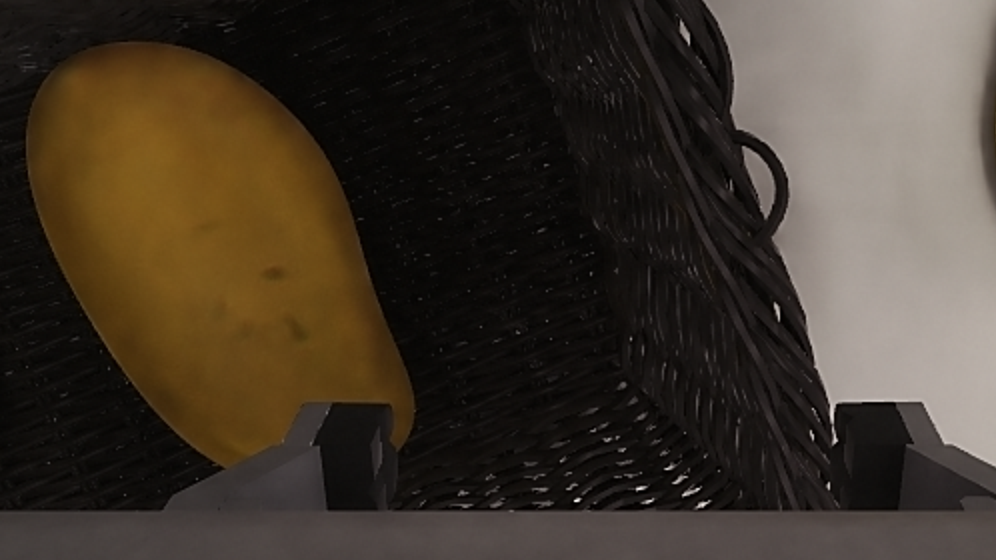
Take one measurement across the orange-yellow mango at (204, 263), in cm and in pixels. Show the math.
Real size ≈ 6.2 cm
Endpoints: (82, 306), (351, 212)
Size in pixels = √((351 − 82)² + (306 − 212)²) = 285 px
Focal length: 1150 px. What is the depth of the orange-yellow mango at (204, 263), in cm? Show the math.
Distance from the camera = focal length × real size ÷ size in pixels = 1150 × 6.2 ÷ 285 = 25.0 cm
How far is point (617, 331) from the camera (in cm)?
31.5
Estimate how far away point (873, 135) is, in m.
0.318
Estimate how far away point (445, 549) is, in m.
0.140
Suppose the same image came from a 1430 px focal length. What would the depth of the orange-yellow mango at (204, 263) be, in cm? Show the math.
Distance from the camera = focal length × real size ÷ size in pixels = 1430 × 6.2 ÷ 285 = 31.1 cm
